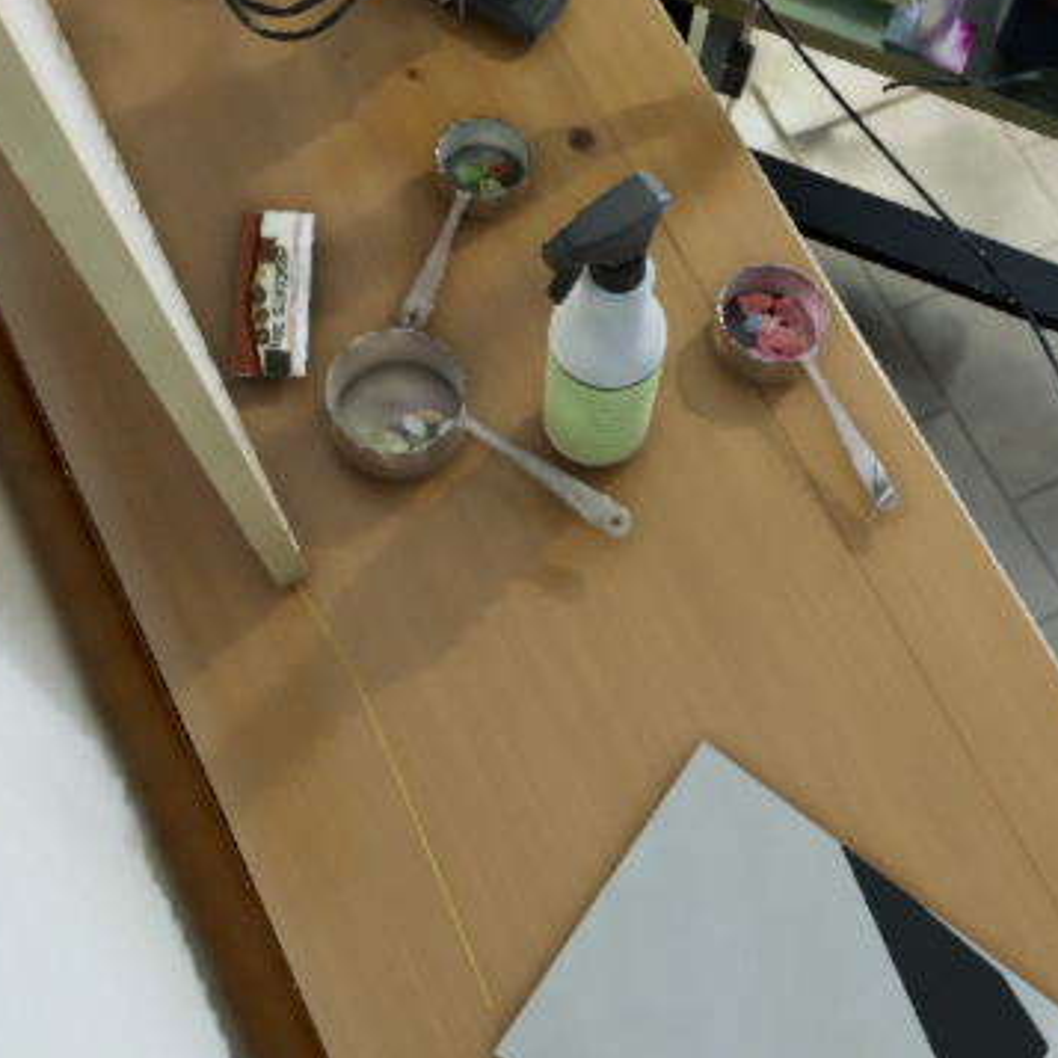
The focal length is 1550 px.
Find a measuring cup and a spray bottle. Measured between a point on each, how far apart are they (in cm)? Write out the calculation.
Measuring cup: pixel (733, 354), depth ≈ 99.4 cm
Spray bottle: pixel (614, 351), depth ≈ 84.8 cm
Gap across the image ≈ 6.8 cm
Depth gap = 99.4 - 84.8 = 14.6 cm
Distance = √(gap across the image² + depth gap²) = √(6.8² + 14.6²) = 16.1 cm
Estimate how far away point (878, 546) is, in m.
0.980
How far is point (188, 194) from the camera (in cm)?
100.5
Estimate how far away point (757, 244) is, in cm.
105.0
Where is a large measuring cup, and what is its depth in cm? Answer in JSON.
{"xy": [407, 368], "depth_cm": 97.9}
